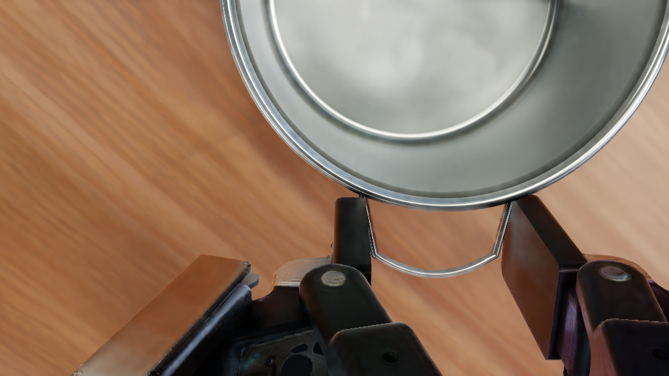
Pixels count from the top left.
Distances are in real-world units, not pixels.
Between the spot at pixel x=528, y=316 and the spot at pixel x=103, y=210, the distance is 13.6 centimetres.
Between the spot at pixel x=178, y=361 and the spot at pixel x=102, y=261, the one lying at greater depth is the spot at pixel x=102, y=261.
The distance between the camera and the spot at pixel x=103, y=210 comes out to 22.1 centimetres.
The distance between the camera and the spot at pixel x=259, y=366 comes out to 11.6 centimetres.
